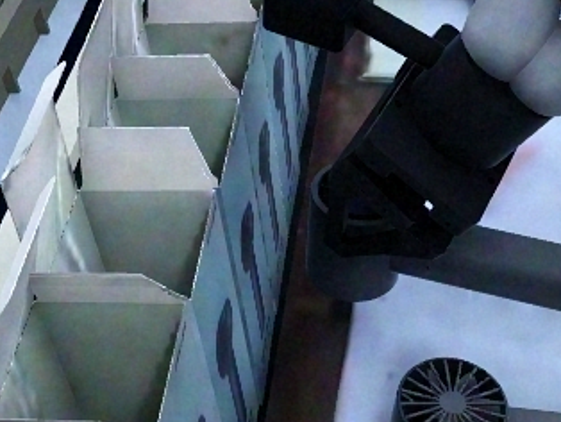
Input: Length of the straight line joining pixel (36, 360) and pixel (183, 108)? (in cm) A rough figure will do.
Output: 16 cm
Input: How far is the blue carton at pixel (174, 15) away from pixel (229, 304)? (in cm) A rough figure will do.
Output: 18 cm
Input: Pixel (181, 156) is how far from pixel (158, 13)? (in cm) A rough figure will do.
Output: 14 cm
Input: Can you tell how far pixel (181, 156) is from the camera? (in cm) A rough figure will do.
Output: 46 cm
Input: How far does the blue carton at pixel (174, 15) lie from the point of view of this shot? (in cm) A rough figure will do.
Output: 57 cm
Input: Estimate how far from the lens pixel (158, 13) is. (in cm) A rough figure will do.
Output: 57 cm
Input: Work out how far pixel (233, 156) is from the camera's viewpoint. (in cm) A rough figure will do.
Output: 50 cm
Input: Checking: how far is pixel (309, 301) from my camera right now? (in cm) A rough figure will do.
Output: 63 cm
